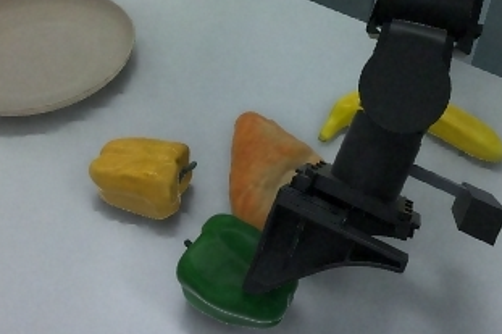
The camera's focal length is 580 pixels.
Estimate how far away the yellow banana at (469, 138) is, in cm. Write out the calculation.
True span ≈ 3.5 cm
Opposite edges: (463, 150), (479, 121)
Span in pixels = √((479 − 463)² + (150 − 121)²) = 33 px
Distance from the camera = focal length × true span / span in pixels = 580 × 3.5 / 33 = 61.5 cm
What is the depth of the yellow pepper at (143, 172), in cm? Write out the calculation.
True span ≈ 8.5 cm
Opposite edges: (98, 158), (187, 187)
Span in pixels = √((187 − 98)² + (187 − 158)²) = 94 px
Distance from the camera = focal length × true span / span in pixels = 580 × 8.5 / 94 = 52.4 cm
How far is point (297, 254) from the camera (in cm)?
41.9
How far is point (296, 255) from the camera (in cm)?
41.9
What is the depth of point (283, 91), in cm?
67.9
